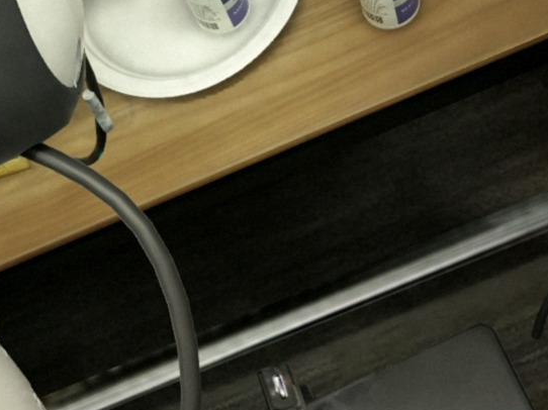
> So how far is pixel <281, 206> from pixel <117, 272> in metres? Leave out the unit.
0.31
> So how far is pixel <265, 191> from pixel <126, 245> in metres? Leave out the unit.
0.26
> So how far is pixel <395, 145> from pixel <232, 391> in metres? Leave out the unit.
0.51
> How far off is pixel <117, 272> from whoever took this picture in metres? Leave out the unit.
2.12
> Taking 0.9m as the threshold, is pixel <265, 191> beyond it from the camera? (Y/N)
Y
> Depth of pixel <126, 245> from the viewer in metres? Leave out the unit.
2.13
